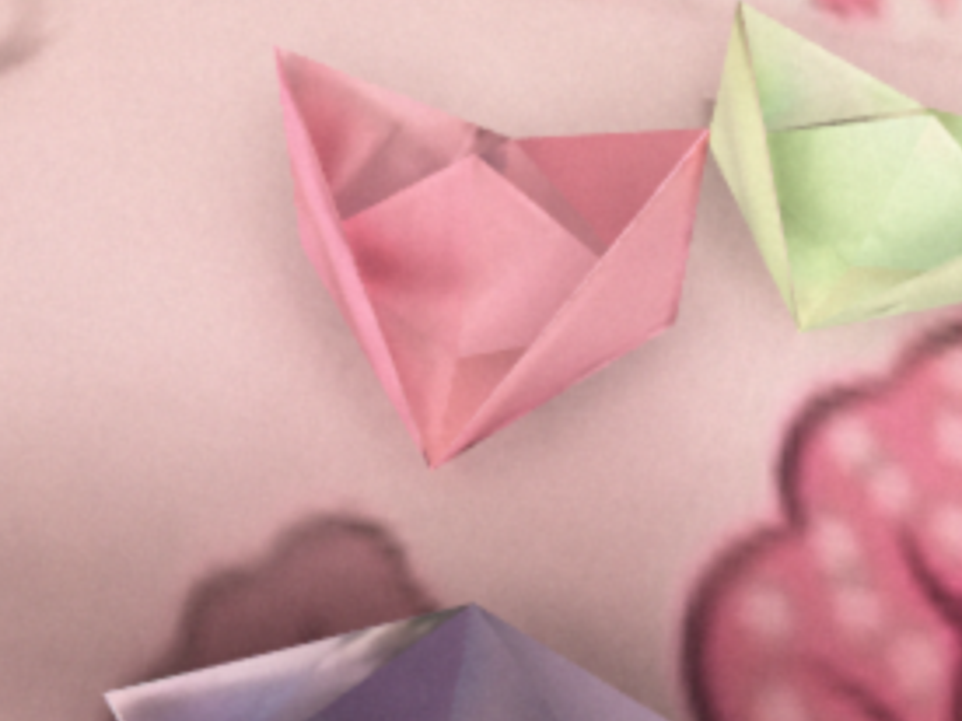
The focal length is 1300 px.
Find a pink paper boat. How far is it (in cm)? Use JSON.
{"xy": [547, 250], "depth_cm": 15.4}
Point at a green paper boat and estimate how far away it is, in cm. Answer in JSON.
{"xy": [851, 190], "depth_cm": 17.1}
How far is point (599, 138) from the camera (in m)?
0.159
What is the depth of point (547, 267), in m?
0.155
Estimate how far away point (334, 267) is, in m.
0.157
